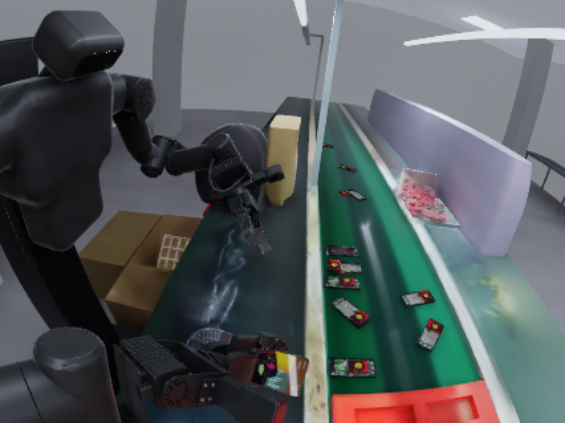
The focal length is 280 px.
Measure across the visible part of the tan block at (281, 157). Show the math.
Real size: about 37.7 cm
Edge pixels: (278, 205), (285, 115)
Size in pixels = sqrt((285 - 278)^2 + (205 - 115)^2) = 90 px
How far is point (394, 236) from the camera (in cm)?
110.4
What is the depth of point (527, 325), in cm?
72.8
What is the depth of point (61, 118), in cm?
27.9
